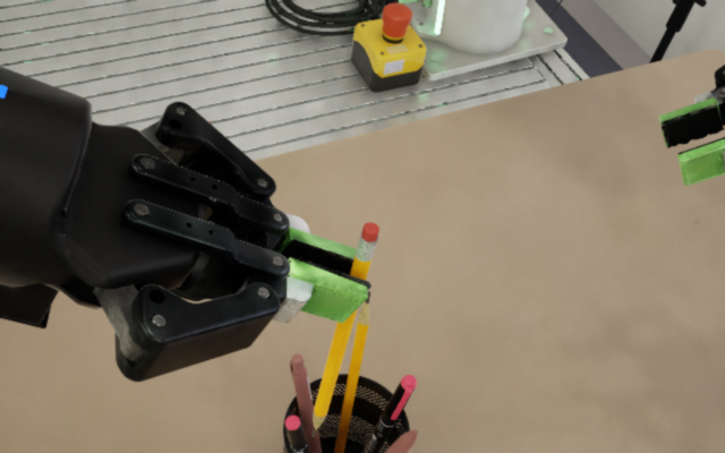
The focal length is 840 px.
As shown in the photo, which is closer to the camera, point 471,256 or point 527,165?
point 471,256

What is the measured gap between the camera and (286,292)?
330 millimetres

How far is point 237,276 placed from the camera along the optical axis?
327mm

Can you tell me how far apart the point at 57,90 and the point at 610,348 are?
0.561 meters

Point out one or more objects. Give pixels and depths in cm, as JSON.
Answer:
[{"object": "yellow pencil", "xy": [332, 360], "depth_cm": 39.9}, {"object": "black pen", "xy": [378, 432], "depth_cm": 56.9}, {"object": "emergency stop button", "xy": [400, 63], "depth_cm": 109.2}, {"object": "dusty pink pen", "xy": [398, 446], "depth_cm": 51.3}]

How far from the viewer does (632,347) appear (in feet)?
2.407

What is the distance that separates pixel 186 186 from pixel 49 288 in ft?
0.207

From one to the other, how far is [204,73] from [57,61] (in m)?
0.188

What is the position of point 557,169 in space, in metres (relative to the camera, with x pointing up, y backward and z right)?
(0.059, -0.868, 0.202)

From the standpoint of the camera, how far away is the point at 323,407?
42.6 cm

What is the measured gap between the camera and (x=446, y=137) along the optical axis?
881mm

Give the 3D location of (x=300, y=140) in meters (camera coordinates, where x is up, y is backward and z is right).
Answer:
(0.106, -1.042, -0.077)

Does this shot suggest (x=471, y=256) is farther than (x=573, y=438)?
Yes

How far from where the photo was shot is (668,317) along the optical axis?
75.9cm

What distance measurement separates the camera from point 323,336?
705mm

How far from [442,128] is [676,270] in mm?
274

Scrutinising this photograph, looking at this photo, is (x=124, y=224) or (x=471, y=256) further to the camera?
(x=471, y=256)

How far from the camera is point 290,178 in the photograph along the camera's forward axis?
32.21 inches
